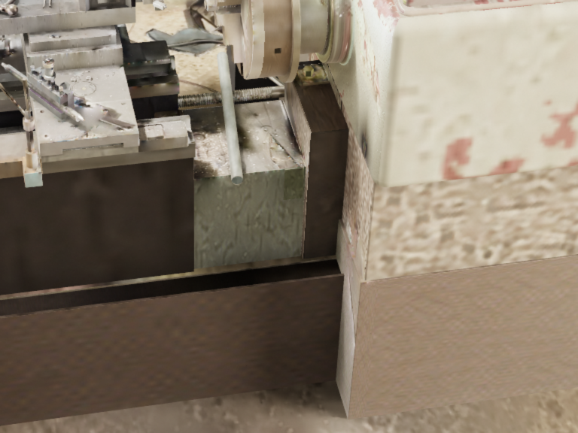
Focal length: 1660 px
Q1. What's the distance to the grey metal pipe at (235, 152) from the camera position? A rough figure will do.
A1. 4.2 m.

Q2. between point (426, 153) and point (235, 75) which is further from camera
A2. That's point (235, 75).

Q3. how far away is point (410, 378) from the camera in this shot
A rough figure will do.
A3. About 4.4 m.

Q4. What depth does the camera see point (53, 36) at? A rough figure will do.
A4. Maybe 4.0 m.

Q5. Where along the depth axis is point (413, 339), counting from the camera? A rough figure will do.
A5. About 4.3 m from the camera.

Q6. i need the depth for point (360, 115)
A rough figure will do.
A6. 4.0 m from the camera.

